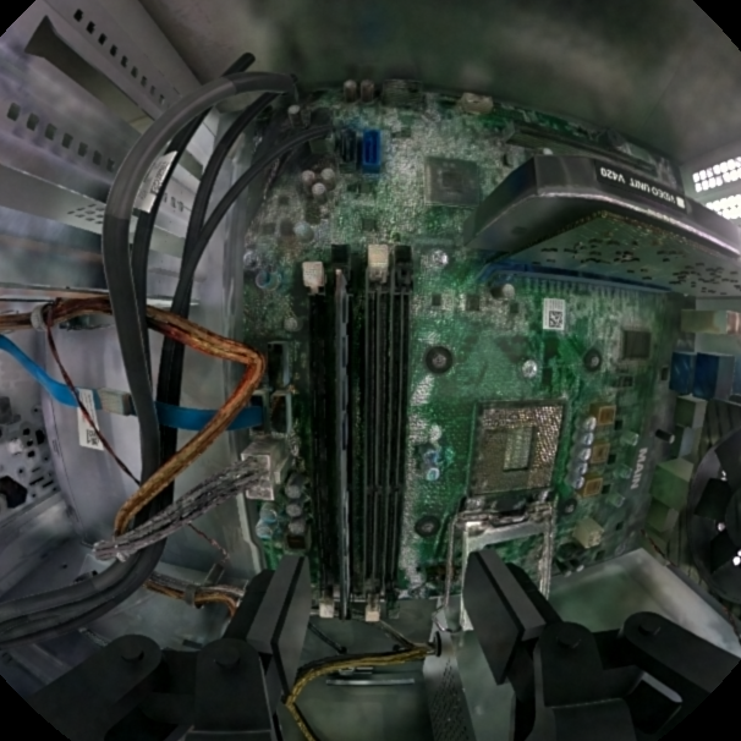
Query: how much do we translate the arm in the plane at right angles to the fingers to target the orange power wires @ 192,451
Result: 5.7cm left; 3.9cm up
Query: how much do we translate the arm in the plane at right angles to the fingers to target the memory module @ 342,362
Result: 1.4cm left; 6.4cm up
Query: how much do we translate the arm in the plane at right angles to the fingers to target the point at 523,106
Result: 6.9cm right; 18.4cm up
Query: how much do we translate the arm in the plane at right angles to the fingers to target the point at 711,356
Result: 16.6cm right; 6.6cm up
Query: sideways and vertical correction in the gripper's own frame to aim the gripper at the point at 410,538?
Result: 1.4cm right; 1.7cm down
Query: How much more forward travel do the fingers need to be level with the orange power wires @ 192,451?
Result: ~0.7cm
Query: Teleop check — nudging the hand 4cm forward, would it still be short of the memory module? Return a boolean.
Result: False
